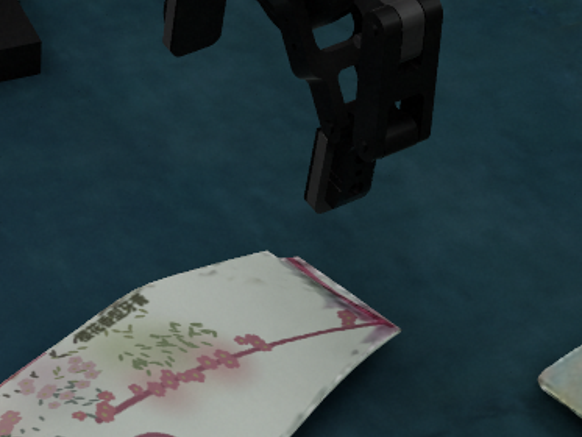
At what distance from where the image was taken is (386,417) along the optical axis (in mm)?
1138

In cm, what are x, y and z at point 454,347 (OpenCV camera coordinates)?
(6.7, 5.3, 117.1)

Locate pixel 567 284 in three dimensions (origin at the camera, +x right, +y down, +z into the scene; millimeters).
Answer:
(117, 28, 1205)

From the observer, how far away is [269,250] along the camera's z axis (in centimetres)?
120.8

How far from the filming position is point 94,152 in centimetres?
124.9

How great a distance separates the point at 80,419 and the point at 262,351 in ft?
0.290

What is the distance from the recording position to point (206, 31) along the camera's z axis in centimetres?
105.4

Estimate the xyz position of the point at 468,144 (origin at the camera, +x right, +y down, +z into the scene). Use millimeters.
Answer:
(79, -33, 1271)

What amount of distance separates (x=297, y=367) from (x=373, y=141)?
0.650ft

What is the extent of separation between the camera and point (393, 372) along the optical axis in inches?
45.58

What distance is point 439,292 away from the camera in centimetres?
119.6

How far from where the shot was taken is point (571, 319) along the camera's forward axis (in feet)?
3.902

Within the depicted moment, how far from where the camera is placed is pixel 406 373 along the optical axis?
45.58 inches

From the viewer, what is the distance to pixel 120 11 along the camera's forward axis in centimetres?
132.6
